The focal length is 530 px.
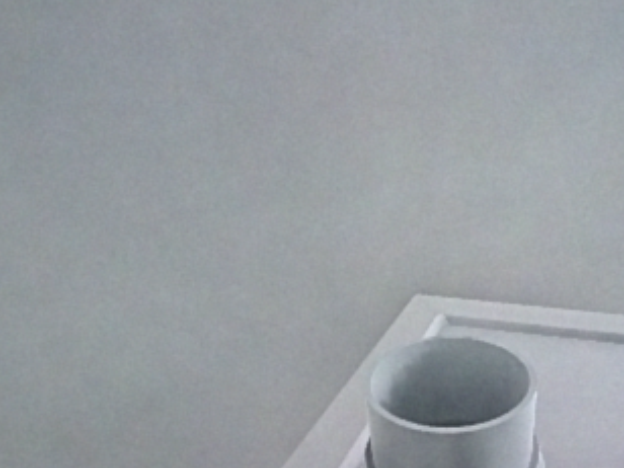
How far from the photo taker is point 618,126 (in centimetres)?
27.2

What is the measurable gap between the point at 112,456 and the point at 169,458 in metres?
0.03

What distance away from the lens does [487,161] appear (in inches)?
11.10

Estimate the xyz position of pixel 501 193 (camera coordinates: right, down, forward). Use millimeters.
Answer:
(106, -23, 286)

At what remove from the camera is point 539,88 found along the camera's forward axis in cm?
27.0

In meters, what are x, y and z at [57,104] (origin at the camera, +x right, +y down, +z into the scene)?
(-0.100, -0.049, 0.288)

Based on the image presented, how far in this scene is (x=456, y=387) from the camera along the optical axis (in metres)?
0.10

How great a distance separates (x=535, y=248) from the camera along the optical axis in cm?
29.4

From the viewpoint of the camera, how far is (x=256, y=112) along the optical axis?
0.929ft

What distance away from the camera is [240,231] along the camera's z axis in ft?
0.99

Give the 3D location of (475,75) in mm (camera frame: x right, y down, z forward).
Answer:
(84, -76, 271)

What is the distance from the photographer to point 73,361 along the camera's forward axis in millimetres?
328

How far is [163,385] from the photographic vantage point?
0.33 meters
